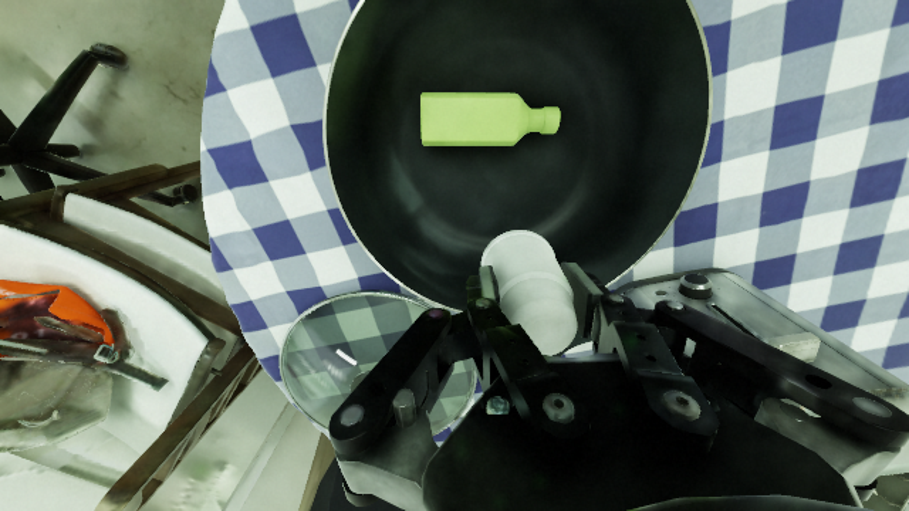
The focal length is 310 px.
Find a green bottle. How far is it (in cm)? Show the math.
Position in the image: (443, 127)
Opposite edges: (420, 119), (559, 119)
Size in pixels = 559 - 420 = 139 px
True size ~ 11.7 cm
Depth = focal length * true size / size in pixels = 310 * 11.7 / 139 = 26.1 cm
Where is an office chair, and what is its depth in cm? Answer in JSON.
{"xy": [27, 145], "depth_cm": 83.1}
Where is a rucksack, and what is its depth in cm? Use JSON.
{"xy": [46, 399], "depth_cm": 53.7}
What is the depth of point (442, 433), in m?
0.449
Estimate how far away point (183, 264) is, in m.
0.715
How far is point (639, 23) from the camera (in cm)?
20.7
